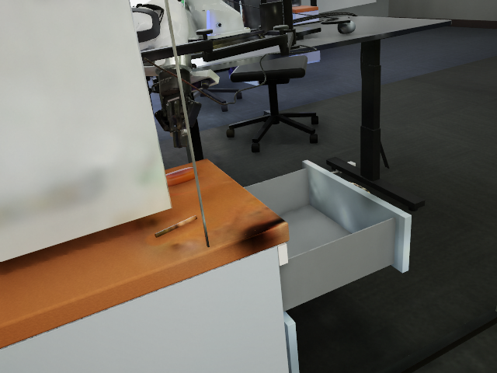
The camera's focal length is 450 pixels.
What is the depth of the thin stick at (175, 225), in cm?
82.3
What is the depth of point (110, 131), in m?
0.685
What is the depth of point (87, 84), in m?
0.646
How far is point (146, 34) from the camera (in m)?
1.018
